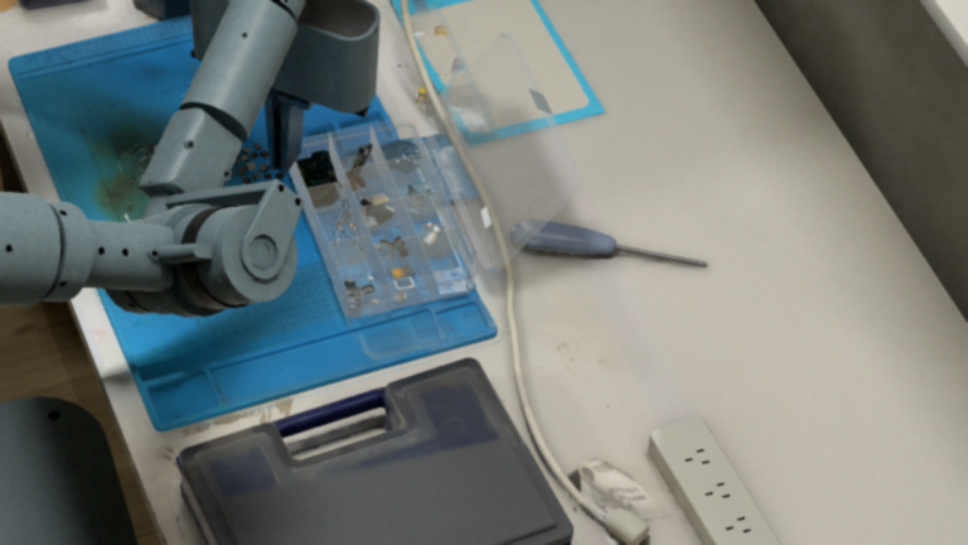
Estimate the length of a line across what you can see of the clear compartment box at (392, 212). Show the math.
Physical size ≈ 11.9 cm
Endpoints: (317, 242), (444, 192)
Apparent size = √((444 - 317)² + (242 - 192)²) = 136 px
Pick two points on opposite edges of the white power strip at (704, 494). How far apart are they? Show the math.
Physical size ≈ 5.2 cm
Endpoints: (681, 509), (737, 474)
Apparent size = √((737 - 681)² + (509 - 474)²) = 66 px
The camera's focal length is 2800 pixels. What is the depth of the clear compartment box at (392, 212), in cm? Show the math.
Depth = focal length × physical size / apparent size = 2800 × 11.9 / 136 = 245.0 cm
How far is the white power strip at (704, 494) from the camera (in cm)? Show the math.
Depth = focal length × physical size / apparent size = 2800 × 5.2 / 66 = 220.6 cm
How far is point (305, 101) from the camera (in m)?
2.256
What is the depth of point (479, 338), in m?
2.323
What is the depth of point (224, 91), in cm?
199.4
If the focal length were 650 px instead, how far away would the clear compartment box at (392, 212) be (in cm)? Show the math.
Depth = focal length × physical size / apparent size = 650 × 11.9 / 136 = 56.9 cm
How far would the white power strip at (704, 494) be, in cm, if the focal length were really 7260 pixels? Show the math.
Depth = focal length × physical size / apparent size = 7260 × 5.2 / 66 = 572.0 cm
